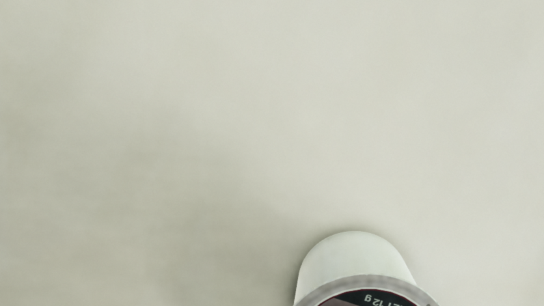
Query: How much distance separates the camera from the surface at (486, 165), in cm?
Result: 24
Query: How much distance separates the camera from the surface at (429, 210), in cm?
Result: 24
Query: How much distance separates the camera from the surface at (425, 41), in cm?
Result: 22
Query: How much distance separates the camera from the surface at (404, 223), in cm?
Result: 24
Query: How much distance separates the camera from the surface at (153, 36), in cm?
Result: 23
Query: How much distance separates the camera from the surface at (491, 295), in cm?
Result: 25
